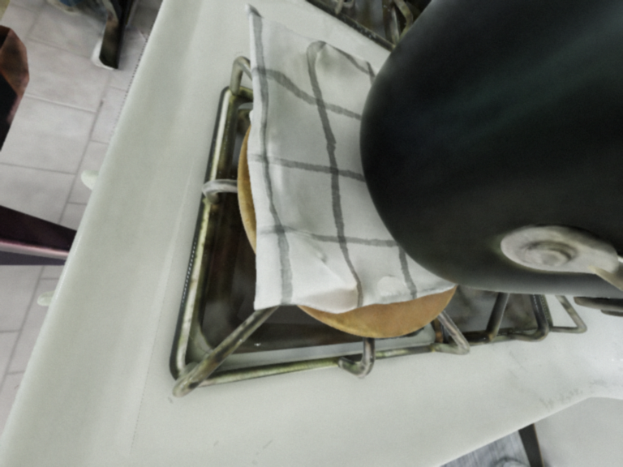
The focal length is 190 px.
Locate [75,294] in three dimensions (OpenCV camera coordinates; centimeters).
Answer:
(-11.3, 2.9, 9.0)

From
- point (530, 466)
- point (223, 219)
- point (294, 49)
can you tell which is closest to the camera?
point (294, 49)

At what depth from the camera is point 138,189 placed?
0.376ft

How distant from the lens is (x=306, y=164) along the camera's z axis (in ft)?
0.32

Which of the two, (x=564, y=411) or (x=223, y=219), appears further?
(x=564, y=411)

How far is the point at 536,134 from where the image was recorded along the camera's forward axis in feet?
0.16

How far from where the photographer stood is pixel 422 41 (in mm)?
71

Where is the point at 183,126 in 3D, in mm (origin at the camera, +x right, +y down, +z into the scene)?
(-94, -79, 139)

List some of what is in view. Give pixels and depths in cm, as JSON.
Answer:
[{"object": "grate", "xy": [189, 379], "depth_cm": 7.9}]

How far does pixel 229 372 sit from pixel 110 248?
9.6 cm

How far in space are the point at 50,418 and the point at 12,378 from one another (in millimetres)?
1109

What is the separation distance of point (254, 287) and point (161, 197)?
8.9cm

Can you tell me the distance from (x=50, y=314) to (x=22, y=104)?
143.8cm

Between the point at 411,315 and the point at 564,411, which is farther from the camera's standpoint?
the point at 564,411

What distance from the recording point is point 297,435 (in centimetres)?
11.8

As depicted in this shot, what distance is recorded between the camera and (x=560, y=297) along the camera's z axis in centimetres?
22.3

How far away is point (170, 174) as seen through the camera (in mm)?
128

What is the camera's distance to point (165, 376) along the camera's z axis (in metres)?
0.10
